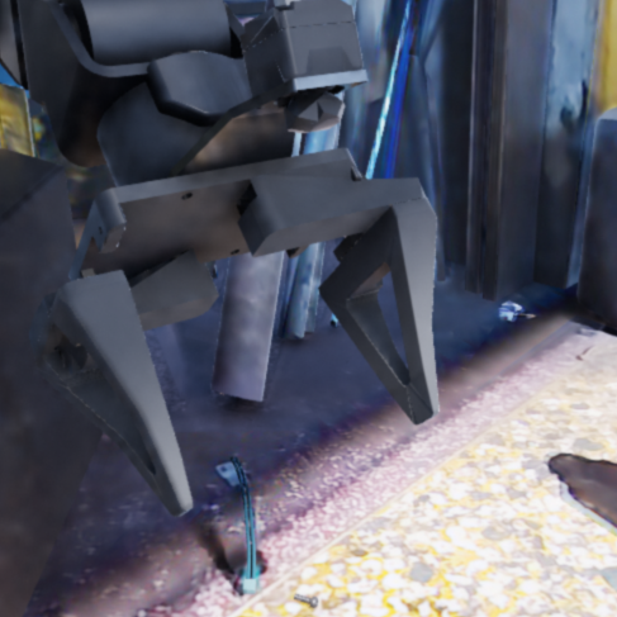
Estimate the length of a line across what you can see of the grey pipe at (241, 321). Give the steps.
True size ~ 4.7 cm
Edge pixels: (220, 319), (273, 326)
Size in pixels = sqrt((273 - 220)**2 + (326 - 319)**2) = 53 px
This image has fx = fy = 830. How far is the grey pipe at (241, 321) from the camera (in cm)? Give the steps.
Depth = focal length * true size / size in pixels = 830 * 4.7 / 53 = 73.6 cm
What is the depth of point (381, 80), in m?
1.047
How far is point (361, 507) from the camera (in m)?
0.607
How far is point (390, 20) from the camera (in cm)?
100.9
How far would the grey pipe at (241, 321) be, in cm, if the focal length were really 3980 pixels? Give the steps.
Depth = focal length * true size / size in pixels = 3980 * 4.7 / 53 = 352.9 cm
